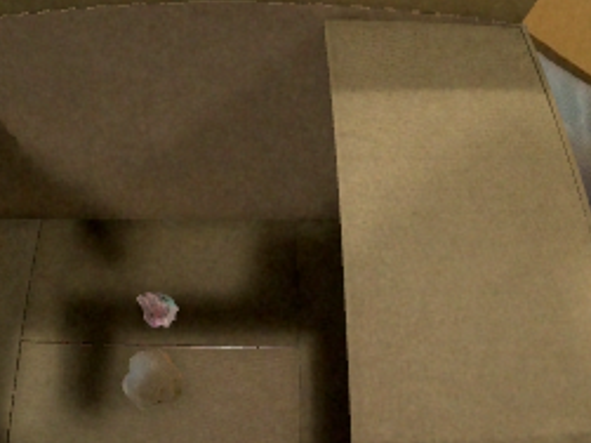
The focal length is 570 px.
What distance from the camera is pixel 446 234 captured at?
0.251 m

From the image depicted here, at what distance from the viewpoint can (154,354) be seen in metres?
0.433

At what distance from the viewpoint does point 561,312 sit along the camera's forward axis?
0.756ft

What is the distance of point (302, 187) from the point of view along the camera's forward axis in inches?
18.93

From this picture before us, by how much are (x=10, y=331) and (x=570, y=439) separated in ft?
1.456

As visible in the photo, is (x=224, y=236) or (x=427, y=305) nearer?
(x=427, y=305)

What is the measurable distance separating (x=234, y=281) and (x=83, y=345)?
0.473ft

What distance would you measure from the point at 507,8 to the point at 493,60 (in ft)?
0.120

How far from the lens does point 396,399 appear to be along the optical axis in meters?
0.215

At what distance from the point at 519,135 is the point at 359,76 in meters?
0.091

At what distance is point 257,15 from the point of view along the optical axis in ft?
1.048

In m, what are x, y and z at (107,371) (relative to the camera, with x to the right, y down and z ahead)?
(-0.158, 0.125, 0.446)

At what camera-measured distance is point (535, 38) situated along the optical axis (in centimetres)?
42.7

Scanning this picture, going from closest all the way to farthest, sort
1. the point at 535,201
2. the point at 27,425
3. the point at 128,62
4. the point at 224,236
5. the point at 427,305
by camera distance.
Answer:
the point at 427,305 → the point at 535,201 → the point at 128,62 → the point at 27,425 → the point at 224,236

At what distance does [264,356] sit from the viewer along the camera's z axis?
1.518 feet

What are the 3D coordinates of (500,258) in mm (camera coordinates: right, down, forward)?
(92, 15, 244)

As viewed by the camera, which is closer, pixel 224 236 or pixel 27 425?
pixel 27 425
